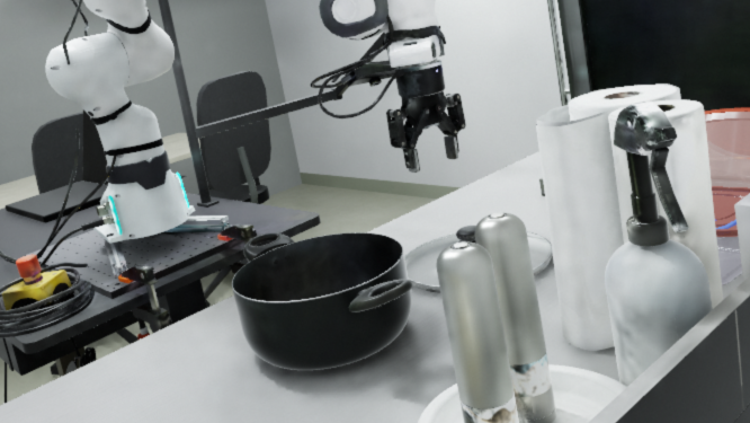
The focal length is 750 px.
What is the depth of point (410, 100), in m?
1.158
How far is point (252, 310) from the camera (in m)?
0.967
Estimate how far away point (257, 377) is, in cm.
97.9
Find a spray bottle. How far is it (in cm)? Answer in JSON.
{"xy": [652, 300], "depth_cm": 72.0}
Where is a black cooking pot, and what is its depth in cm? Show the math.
Location: (300, 322)
Opposite edges: (235, 302), (410, 300)
Span in the image = √((410 - 235)² + (302 - 300)²) = 175 px
True span ≈ 23.4 cm
Distance from the camera = focal length · true span / span in the image = 750 · 23.4 / 175 = 100.3 cm
